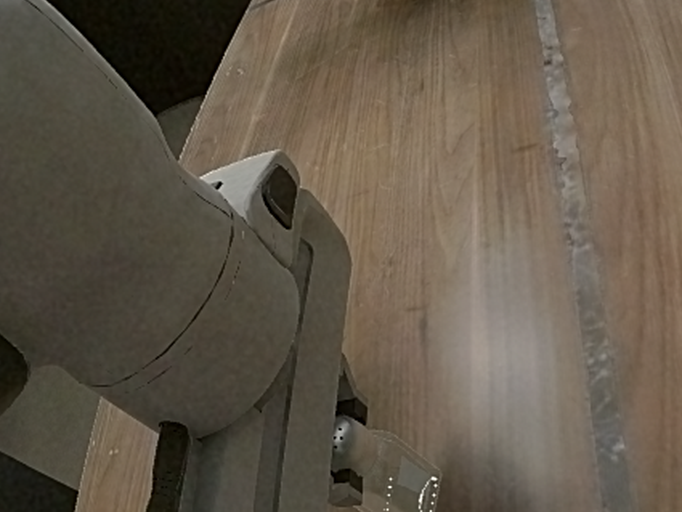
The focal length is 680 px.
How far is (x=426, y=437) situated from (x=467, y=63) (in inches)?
15.61

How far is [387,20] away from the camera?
2.619ft

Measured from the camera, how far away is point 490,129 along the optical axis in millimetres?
583

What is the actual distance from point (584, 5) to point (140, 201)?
1.918 feet

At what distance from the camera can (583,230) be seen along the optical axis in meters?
0.467

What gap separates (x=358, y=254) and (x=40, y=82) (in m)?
0.413

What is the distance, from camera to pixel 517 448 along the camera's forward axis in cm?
39.5

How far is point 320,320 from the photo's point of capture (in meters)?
0.328

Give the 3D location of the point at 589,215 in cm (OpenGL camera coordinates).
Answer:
(18.1, 3.1, -47.2)

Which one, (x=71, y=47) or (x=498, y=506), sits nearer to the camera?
(x=71, y=47)

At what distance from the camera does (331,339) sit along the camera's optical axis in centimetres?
33.2

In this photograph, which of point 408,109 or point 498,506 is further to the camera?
point 408,109

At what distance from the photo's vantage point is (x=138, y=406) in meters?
0.234

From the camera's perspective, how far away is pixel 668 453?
0.342 meters

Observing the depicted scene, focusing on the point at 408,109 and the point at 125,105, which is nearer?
the point at 125,105

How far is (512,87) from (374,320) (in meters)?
0.261

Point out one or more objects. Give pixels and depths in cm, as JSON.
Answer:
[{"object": "clear glass shaker", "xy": [397, 495], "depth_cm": 35.8}]

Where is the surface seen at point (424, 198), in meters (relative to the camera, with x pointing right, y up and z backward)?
(0.070, 0.049, -0.570)
